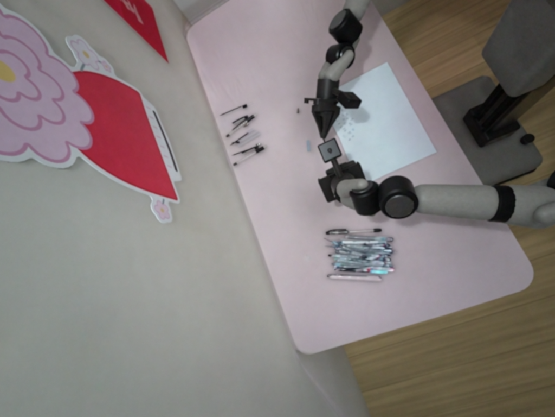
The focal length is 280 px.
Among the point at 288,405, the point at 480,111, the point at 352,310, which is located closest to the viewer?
the point at 288,405

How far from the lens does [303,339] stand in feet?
2.491

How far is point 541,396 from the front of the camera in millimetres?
1163

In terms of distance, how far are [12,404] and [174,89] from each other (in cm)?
72.6

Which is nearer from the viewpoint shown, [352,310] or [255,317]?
[255,317]

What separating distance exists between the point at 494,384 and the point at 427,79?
1.493 metres

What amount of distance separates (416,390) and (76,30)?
5.641ft

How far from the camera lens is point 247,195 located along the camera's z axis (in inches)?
34.53

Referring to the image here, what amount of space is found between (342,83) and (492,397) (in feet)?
4.764

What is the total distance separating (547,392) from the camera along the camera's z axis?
115.9cm

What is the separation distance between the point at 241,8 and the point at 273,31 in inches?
6.91

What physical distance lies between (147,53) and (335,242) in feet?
2.232

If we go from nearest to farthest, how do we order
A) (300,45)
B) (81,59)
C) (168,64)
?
(81,59), (168,64), (300,45)

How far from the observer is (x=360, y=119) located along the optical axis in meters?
0.805

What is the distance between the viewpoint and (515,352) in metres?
1.210

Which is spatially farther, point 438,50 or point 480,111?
point 438,50

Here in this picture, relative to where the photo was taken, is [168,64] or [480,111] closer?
[168,64]

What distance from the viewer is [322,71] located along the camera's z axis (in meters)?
0.694

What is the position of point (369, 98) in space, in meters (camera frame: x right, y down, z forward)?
(0.268, -0.320, 0.808)

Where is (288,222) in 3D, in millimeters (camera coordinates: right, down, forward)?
(31, 43, 824)

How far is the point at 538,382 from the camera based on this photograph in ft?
3.846

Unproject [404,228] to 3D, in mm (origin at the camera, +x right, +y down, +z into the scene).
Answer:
(332, 52, 729)

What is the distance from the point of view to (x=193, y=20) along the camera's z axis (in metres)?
1.249
